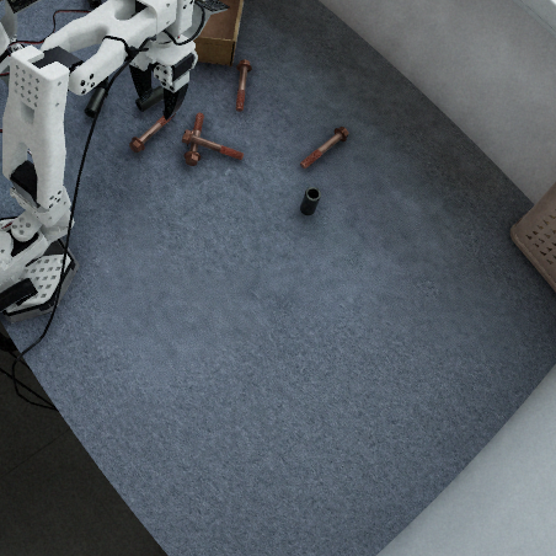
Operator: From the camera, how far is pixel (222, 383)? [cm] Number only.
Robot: 57.7
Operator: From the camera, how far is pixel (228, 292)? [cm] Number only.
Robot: 61.1
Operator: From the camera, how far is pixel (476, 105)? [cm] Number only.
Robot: 68.0
